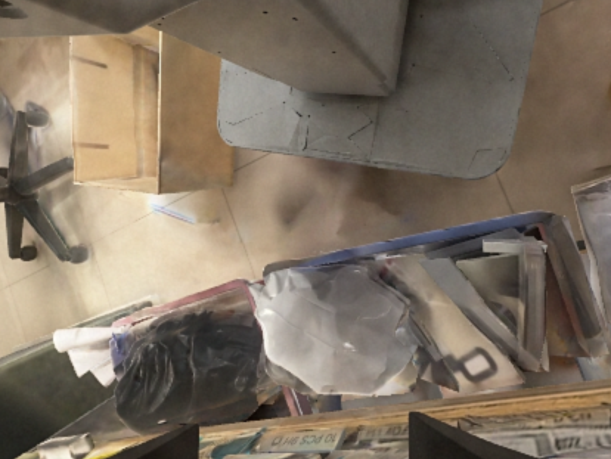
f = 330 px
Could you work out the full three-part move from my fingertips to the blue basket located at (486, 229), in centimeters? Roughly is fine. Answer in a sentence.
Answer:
In the end effector's own frame, reaching the blue basket located at (486, 229) takes a move of 21 cm to the right, 4 cm up and 32 cm forward.
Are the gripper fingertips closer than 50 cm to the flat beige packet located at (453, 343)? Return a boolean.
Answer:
True
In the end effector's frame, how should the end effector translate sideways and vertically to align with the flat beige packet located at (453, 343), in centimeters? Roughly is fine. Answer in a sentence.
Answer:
Aligning the claw with the flat beige packet located at (453, 343) in the tool frame takes 18 cm to the right and 11 cm down.
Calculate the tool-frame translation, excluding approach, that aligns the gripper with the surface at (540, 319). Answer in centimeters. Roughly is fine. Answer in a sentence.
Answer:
The sideways and vertical offset from the gripper's axis to the surface at (540, 319) is 25 cm to the right and 5 cm down.
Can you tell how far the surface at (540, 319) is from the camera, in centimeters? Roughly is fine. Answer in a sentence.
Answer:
The surface at (540, 319) lies at roughly 36 cm from the camera.
